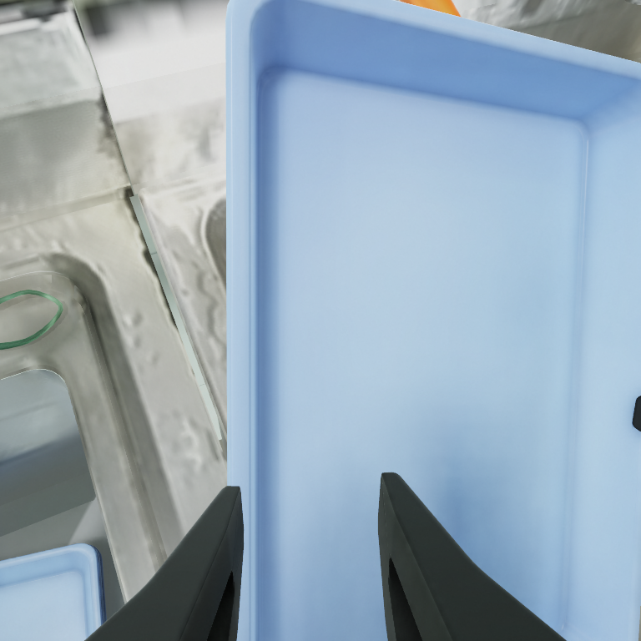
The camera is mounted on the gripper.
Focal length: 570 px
Q1. the depth at the spot at (x=571, y=112)? Reply in plain English.
A1. The depth is 257 mm.

Q2. So how far away from us is the spot at (x=534, y=368) in this picture? Reply in plain English.
A2. That's 267 mm.

Q3. Estimate the camera's range to the spot at (x=560, y=256). Reply in plain English.
A3. 268 mm, roughly.

